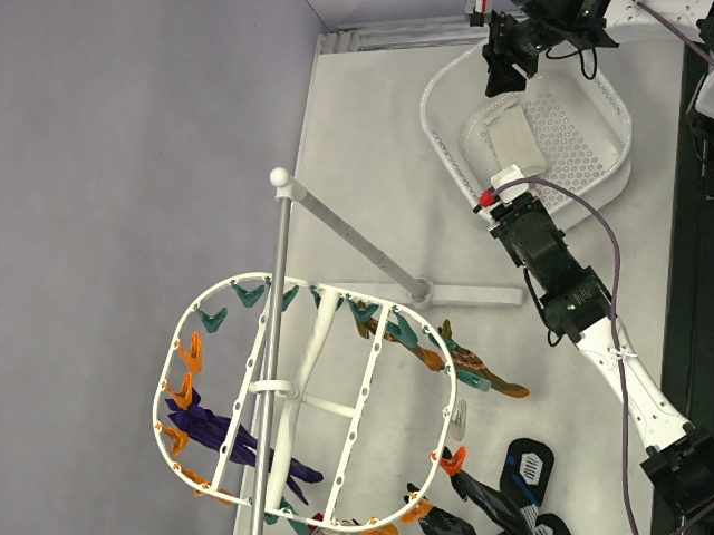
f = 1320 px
Operator: If I'm looking through this camera, how far away is the purple sock located at (314, 476), in metres? No need to be exact. Leave out the unit.
Robot: 2.2
Operator: What's the z-distance of the white clip hanger located at (213, 322) from the camera, in metres? No need to be exact. Leave out the unit.
Robot: 1.9
Operator: Along the viewing direction, how far away is pixel (369, 16), in metres? No need to be exact. Leave out the unit.
Robot: 2.6
